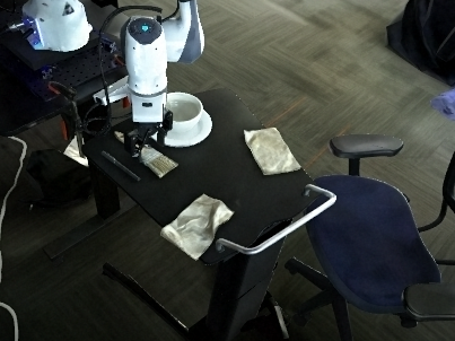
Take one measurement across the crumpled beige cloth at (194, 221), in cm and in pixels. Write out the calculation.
True size: about 10.3 cm
Endpoints: (181, 211), (214, 236)
Apparent size = sqrt((214 - 181)^2 + (236 - 211)^2) = 41 px
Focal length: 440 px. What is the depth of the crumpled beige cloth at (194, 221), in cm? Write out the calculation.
Distance = focal length * true size / apparent size = 440 * 10.3 / 41 = 110.5 cm
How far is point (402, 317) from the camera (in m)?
1.659
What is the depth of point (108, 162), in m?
1.144
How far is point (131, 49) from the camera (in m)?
0.870
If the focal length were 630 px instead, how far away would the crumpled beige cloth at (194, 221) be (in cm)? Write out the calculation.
Distance = focal length * true size / apparent size = 630 * 10.3 / 41 = 158.3 cm
